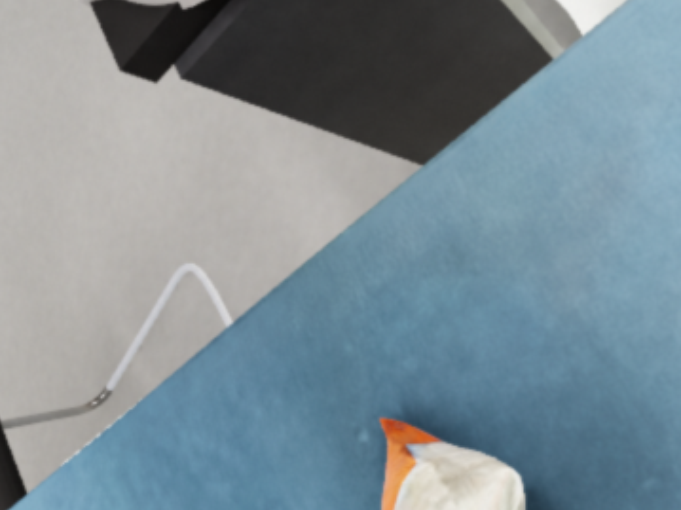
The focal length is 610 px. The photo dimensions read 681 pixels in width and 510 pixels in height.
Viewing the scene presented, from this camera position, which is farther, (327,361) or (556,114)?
(327,361)

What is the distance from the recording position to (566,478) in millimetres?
204

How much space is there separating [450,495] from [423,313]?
0.076m

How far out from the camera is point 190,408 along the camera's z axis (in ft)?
1.041

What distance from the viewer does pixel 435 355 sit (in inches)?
9.35

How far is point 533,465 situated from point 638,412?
0.141 feet

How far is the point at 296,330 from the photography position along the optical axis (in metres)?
0.279

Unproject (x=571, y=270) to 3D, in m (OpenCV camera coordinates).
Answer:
(0.082, 0.005, 0.207)

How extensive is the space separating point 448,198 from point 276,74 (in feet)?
0.538

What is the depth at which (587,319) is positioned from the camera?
20.3 cm

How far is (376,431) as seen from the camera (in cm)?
25.2

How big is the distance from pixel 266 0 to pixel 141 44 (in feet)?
0.209

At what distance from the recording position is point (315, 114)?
40.7 centimetres

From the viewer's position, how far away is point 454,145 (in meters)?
0.237

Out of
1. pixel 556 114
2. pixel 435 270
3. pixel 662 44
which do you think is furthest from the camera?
pixel 435 270

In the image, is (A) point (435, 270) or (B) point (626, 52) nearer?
(B) point (626, 52)

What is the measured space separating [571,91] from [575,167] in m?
0.027

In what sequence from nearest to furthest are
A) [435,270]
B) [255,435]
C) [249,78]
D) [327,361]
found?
[435,270] → [327,361] → [255,435] → [249,78]

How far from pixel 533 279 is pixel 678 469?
0.259 feet

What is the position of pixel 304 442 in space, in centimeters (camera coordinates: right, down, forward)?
(-1.5, 8.4, 27.4)

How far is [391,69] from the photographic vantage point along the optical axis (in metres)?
0.397

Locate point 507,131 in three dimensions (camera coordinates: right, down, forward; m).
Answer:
(0.062, -0.046, 0.224)
